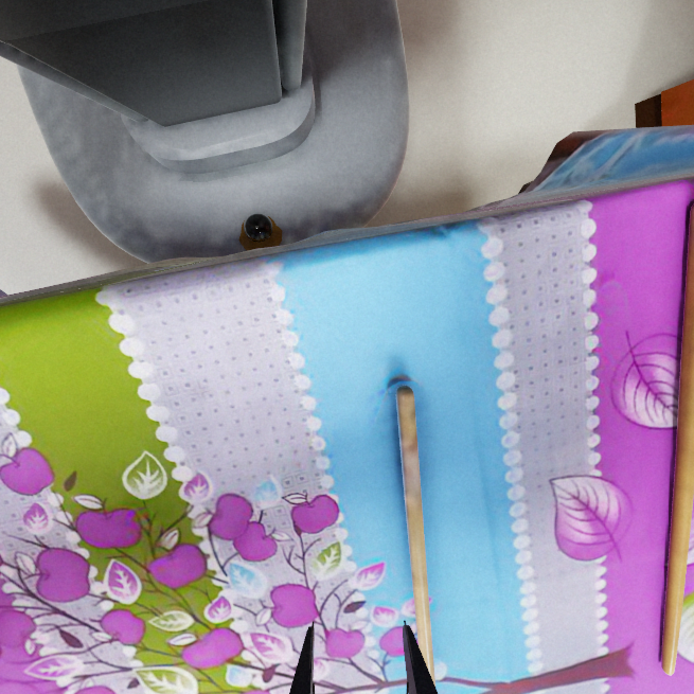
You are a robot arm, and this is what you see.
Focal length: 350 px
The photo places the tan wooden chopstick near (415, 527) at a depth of 14.9 cm.
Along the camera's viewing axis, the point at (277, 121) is 41.6 cm out.
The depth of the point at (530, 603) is 17.9 cm.
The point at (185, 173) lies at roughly 47.6 cm from the camera.
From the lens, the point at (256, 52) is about 25.8 cm away.
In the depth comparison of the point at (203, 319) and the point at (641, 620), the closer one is the point at (203, 319).
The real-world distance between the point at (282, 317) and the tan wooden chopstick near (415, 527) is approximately 10.1 cm.
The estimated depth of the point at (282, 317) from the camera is 12.5 cm.
